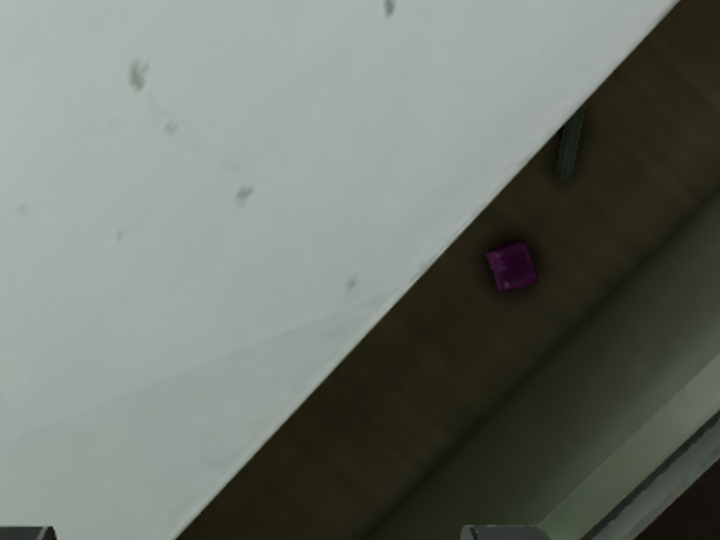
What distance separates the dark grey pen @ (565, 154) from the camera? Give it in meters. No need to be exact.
0.54 meters.

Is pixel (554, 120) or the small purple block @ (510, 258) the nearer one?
Pixel (554, 120).

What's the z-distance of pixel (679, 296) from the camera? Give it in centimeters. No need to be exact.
50 centimeters.

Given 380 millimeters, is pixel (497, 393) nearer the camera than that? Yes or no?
No.

